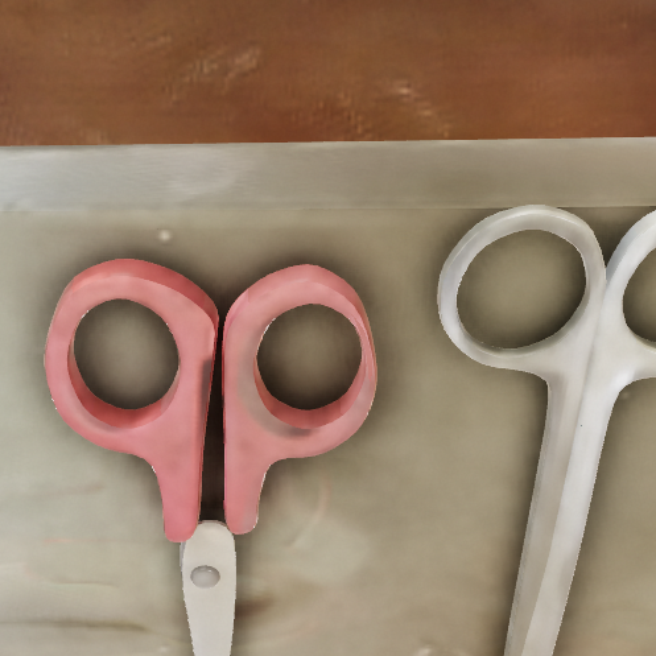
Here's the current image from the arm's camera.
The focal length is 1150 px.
> How far apart, point to point, are pixel <260, 297> and the red scissors at <163, 441> in m? Roughly is fine.
about 0.04 m
> What's the camera-distance offset of pixel <316, 34> beyond pixel <523, 448> in m? Roughly is fine.
about 0.39 m
> distance pixel <486, 507> and pixel <316, 34>
Measure in m. Roughly is fine.
about 0.43 m
> Quick one: depth of pixel <260, 297> in m? Roughly is fine.
about 0.21 m
> Give the depth of the red scissors at <163, 441> relative to the camera. Measure in m. Roughly is fine.
about 0.22 m
> How far off is pixel <486, 507> from whoever took this picture in m? Roughly is fine.
about 0.24 m
> How far does the camera sit from pixel <424, 408> in m? Roughly is fine.
about 0.23 m
> Say the depth of pixel <221, 308>. Measure in m. Roughly is fine.
about 0.22 m
